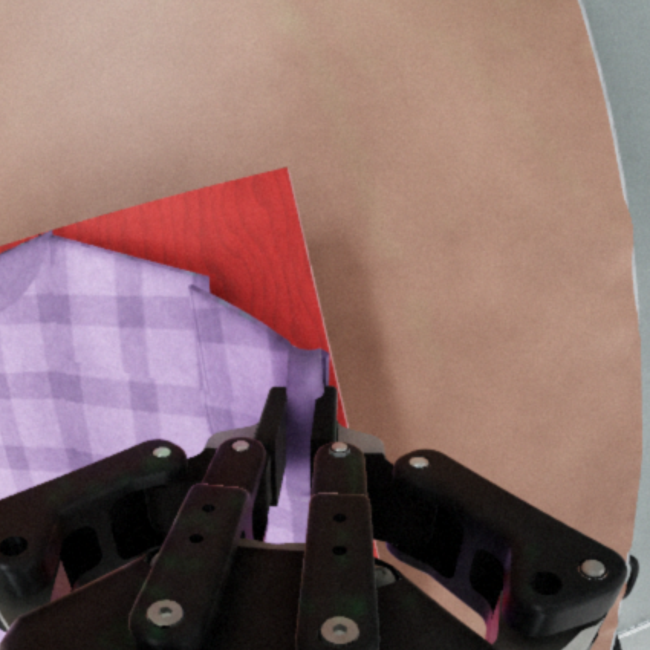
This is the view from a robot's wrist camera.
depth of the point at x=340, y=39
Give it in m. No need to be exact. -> 0.26
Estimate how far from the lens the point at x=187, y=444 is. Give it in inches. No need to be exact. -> 8
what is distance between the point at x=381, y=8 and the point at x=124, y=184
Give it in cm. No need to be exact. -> 19
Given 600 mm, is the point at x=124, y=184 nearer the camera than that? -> Yep.
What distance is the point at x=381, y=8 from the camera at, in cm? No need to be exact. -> 26
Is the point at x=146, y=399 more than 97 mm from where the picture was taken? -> Yep.
